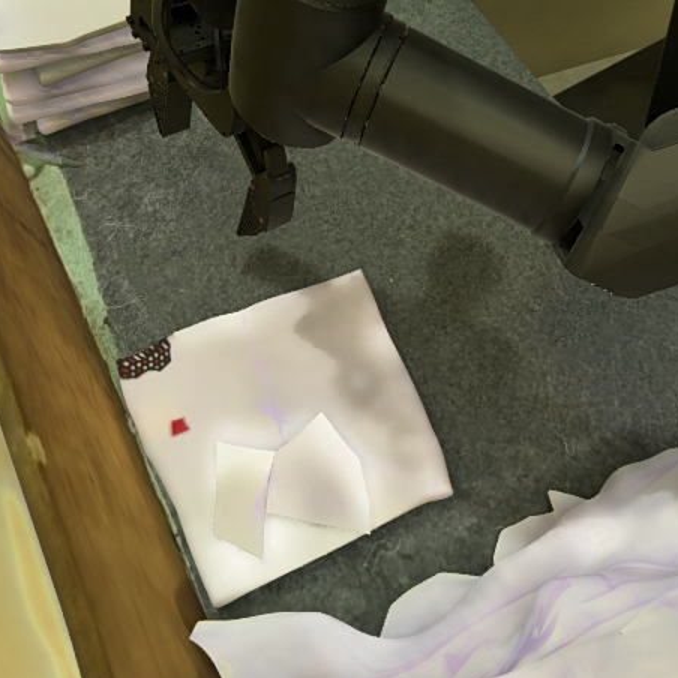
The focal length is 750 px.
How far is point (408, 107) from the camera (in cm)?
41.6
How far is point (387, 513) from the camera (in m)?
0.615
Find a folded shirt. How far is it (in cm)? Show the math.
Pixel: (269, 384)
Opposite edges: (163, 484), (409, 375)
Size in the image = √((409 - 163)² + (484 - 375)²) = 269 px
Real size ≈ 23.1 cm
Distance from the camera = focal length · real size / size in the image = 750 · 23.1 / 269 = 64.4 cm
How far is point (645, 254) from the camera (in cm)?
41.0
